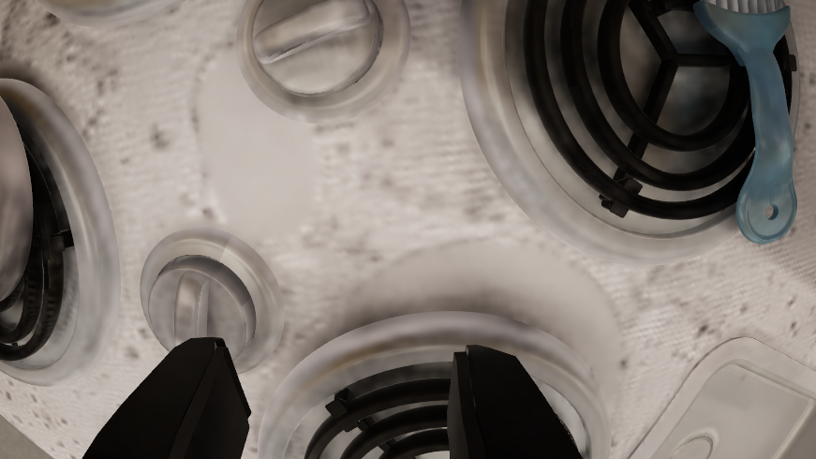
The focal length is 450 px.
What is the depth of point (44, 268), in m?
0.121
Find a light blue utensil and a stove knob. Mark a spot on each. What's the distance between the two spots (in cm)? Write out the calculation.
Light blue utensil: at (739, 11), depth ≈ 10.4 cm
Stove knob: at (339, 22), depth ≈ 11.3 cm
Difference in the image plane ≈ 12.1 cm
Depth difference = 11.3 - 10.4 = 0.9 cm
Total distance = sqrt(difference in the image plane^2 + depth difference^2) = sqrt(12.1^2 + 0.9^2) = 12.1 cm
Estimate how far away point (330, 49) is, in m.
0.120
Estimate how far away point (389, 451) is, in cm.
12.9
